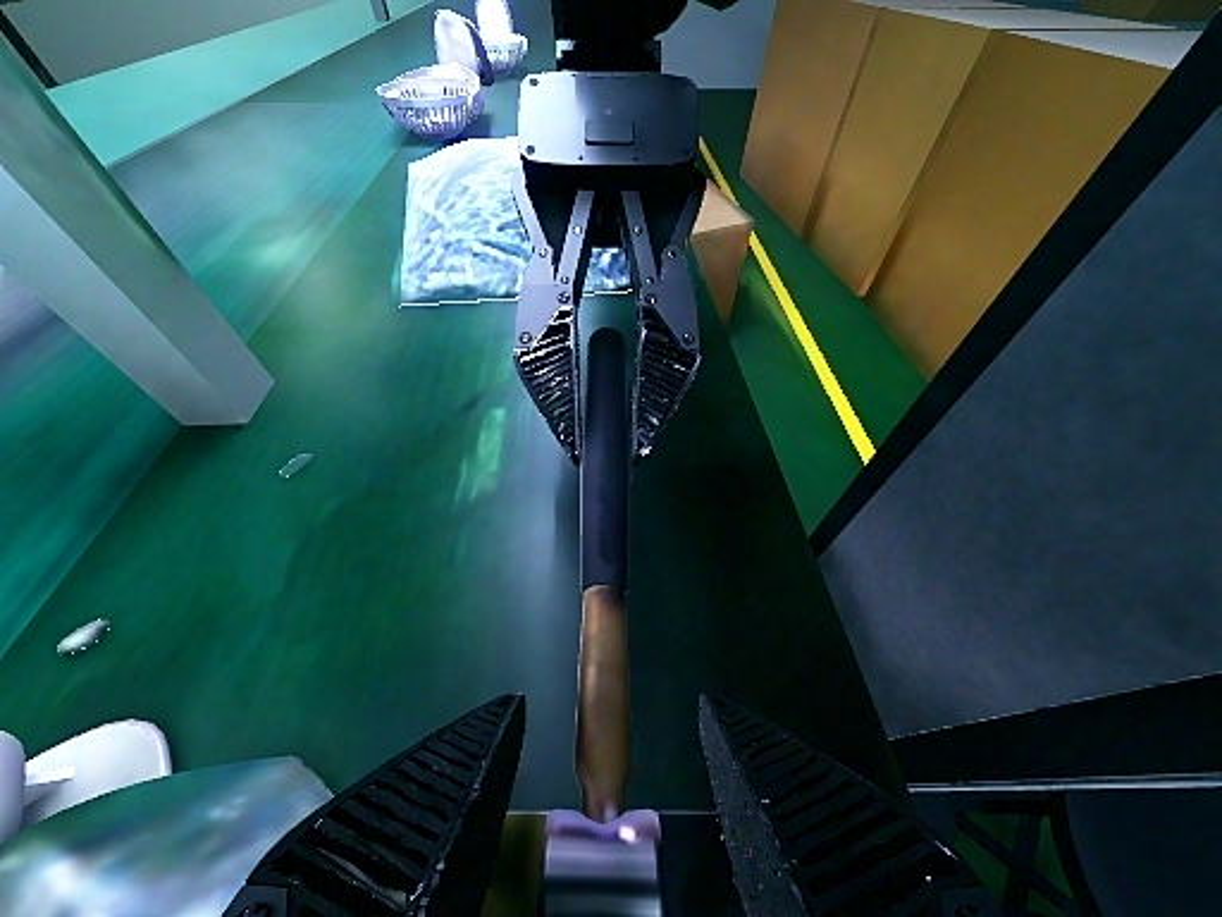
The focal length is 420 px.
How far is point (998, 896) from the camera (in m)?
0.681
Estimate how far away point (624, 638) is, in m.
0.133
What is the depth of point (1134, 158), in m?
0.116
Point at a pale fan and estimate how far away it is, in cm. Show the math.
Pixel: (466, 79)
Edges: (408, 128), (479, 33)
Apparent size = √((479 - 408)² + (128 - 33)²) = 119 px
Real size ≈ 18.7 cm
Depth = focal length · real size / apparent size = 420 · 18.7 / 119 = 66.0 cm
